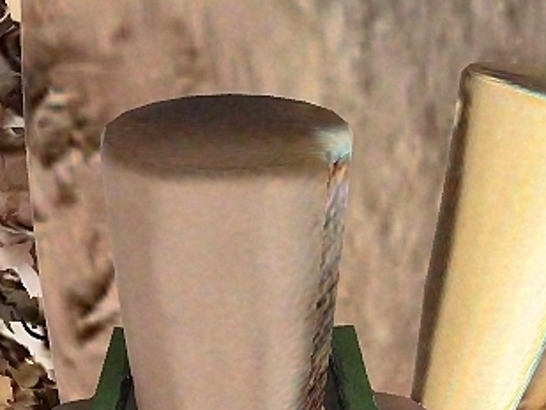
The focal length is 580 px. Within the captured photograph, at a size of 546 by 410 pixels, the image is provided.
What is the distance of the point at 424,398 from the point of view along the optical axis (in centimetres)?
19.3

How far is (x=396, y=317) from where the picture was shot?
0.212 metres

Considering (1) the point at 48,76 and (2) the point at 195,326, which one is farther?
(1) the point at 48,76

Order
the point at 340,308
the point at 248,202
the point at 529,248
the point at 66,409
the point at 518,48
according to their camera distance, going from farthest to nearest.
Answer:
the point at 340,308
the point at 518,48
the point at 529,248
the point at 66,409
the point at 248,202

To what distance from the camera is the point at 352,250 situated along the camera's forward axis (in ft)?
0.652

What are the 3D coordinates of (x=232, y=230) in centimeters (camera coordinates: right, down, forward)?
(-0.7, 0.4, 9.8)

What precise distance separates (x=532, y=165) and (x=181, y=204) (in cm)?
9.4

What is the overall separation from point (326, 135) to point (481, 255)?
0.073 meters

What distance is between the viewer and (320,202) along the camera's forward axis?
10.4 cm

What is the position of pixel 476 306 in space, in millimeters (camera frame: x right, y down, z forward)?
(60, 31, 164)

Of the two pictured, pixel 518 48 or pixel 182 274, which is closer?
pixel 182 274

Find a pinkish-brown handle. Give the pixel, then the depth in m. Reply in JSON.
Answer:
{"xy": [251, 288], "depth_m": 0.105}

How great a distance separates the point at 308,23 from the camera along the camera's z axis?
0.168 meters

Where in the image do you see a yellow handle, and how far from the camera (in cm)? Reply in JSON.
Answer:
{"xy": [522, 175], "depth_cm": 14.3}

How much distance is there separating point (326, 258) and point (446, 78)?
0.093 m

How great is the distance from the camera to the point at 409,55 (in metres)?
0.173

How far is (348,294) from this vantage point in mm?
206

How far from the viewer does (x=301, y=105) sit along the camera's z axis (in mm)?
130

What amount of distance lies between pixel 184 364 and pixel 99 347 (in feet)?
0.359
